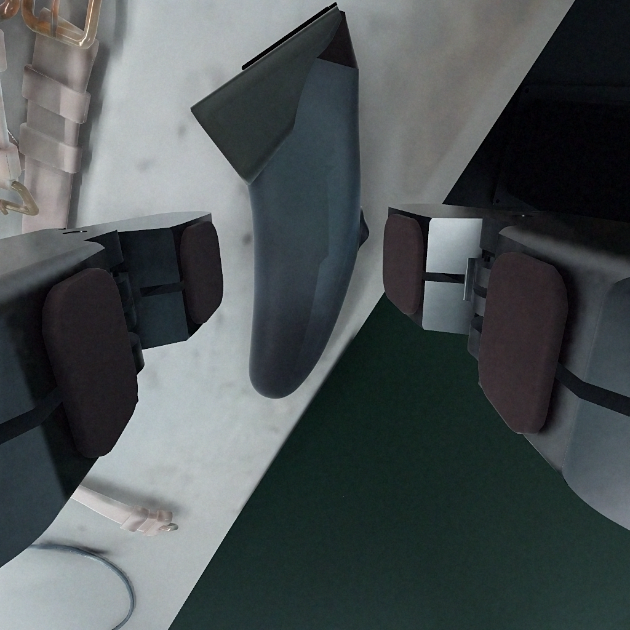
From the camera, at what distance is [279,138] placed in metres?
0.118

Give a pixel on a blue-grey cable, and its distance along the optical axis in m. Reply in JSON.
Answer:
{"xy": [87, 554], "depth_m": 0.315}

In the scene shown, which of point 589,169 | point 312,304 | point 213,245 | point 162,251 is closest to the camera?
point 162,251

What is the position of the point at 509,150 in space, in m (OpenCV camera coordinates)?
(0.306, -0.259, 0.611)

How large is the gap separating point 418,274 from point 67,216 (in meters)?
0.155

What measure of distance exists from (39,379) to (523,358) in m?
0.072

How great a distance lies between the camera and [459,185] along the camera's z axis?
0.648 meters

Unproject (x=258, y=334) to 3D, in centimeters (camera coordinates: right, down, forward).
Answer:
(-2.6, 0.9, 17.6)

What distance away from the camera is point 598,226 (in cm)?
7.4

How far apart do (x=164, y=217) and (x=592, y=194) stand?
20.04 inches

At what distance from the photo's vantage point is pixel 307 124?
0.116m

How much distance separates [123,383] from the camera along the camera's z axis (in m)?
0.073

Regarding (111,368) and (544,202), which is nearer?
(111,368)

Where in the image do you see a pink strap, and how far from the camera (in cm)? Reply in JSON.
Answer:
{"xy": [50, 133], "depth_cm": 15.3}

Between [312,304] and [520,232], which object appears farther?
[312,304]

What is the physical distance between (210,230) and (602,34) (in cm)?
70.9

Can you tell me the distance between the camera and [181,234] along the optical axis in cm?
11.0

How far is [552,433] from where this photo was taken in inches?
2.39

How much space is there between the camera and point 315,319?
166mm
